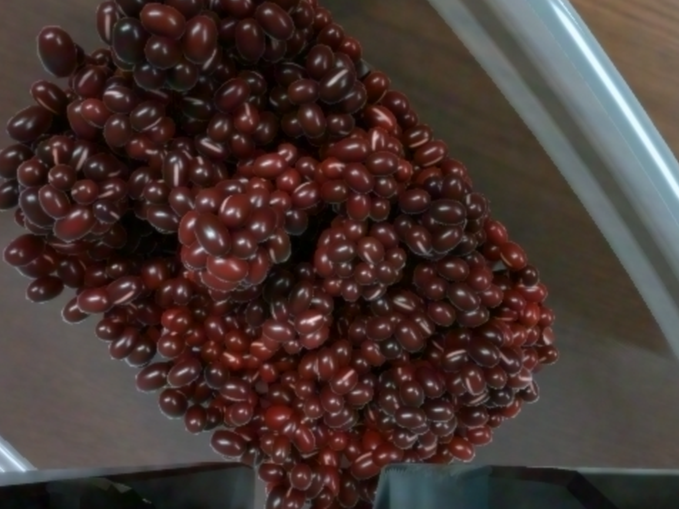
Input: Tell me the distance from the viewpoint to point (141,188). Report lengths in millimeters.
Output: Depth: 99 millimeters.
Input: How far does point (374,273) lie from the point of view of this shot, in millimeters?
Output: Its depth is about 108 millimeters.
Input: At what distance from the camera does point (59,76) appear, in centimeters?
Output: Point (59,76) sits about 8.6 centimeters away.
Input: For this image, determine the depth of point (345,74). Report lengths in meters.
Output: Looks like 0.091 meters.
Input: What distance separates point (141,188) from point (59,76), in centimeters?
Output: Close to 2.5 centimeters.
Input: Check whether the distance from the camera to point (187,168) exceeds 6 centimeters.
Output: Yes.
